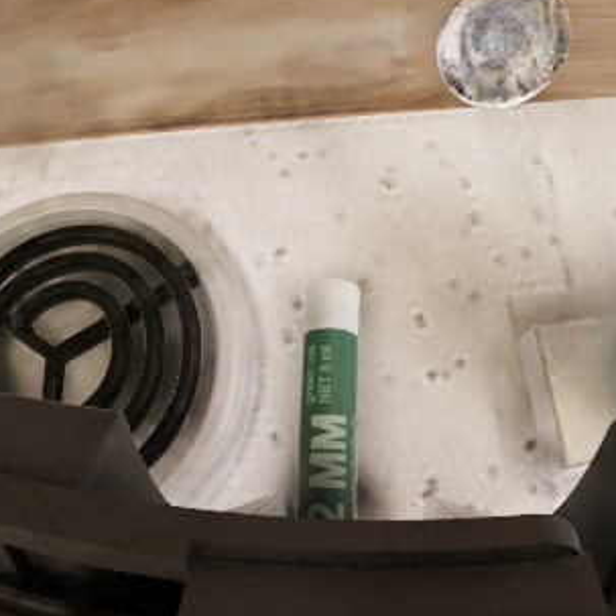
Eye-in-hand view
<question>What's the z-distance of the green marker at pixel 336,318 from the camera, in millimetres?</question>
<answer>Approx. 178 mm</answer>
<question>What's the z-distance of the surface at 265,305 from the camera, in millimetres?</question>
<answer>Approx. 200 mm</answer>
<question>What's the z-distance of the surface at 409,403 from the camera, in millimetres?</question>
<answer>Approx. 183 mm</answer>
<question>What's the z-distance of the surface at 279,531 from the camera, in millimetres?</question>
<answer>Approx. 41 mm</answer>
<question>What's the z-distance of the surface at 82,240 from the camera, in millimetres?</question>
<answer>Approx. 195 mm</answer>
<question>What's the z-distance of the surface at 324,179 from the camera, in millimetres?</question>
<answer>Approx. 219 mm</answer>
